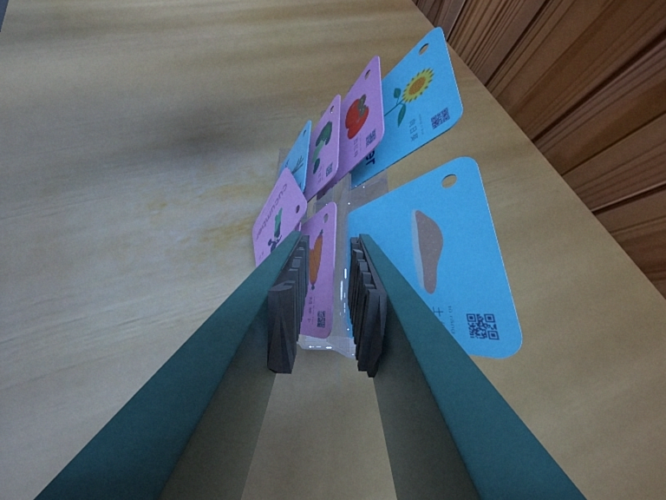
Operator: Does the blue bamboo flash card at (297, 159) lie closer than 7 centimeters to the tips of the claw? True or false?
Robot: False.
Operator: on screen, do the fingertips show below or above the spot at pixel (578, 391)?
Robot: Above.
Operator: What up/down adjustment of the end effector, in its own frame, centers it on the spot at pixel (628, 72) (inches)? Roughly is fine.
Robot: 5 inches up.
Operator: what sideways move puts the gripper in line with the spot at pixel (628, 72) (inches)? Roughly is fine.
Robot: 12 inches right.
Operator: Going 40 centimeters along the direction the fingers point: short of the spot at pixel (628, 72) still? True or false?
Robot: False.
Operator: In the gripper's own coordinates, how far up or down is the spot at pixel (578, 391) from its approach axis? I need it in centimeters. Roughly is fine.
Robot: 16 centimeters down.
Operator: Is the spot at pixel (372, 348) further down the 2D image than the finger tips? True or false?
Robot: True.
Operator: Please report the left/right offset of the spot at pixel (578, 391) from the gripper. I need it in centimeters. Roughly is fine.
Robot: 24 centimeters right.
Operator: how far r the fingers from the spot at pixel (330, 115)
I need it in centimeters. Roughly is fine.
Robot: Roughly 14 centimeters.
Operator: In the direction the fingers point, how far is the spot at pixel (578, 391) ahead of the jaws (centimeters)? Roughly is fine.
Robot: Roughly 5 centimeters.
